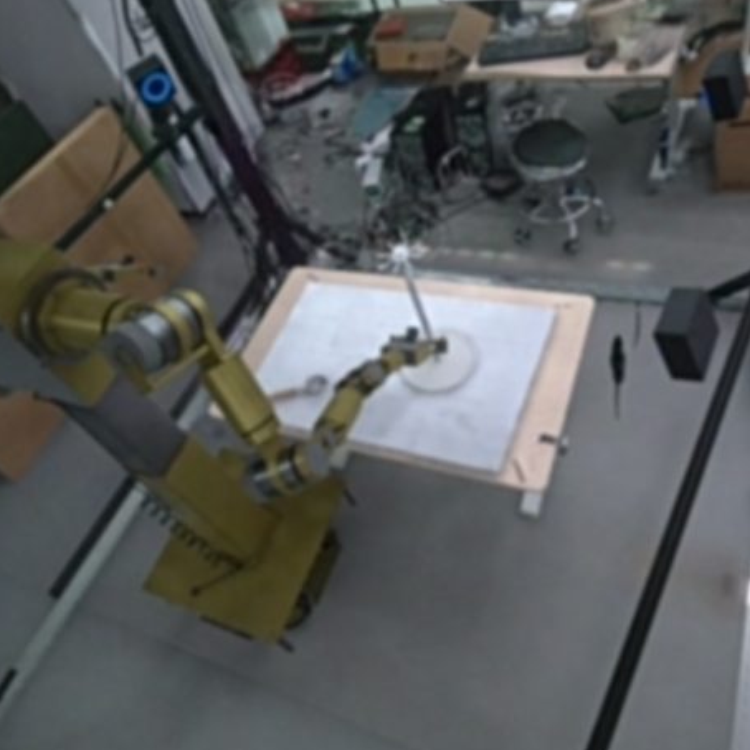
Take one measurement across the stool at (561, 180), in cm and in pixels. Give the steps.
Real span ≈ 53.0 cm
Opposite edges: (559, 119), (565, 252)
Span in pixels = √((565 - 559)² + (252 - 119)²) = 133 px
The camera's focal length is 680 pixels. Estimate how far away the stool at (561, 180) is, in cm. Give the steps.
Depth = focal length · real span / span in pixels = 680 · 53.0 / 133 = 271.0 cm
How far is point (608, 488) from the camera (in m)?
2.153
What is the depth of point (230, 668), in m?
2.119
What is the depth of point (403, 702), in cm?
192.1
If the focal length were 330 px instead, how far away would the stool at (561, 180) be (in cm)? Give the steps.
Depth = focal length · real span / span in pixels = 330 · 53.0 / 133 = 131.5 cm
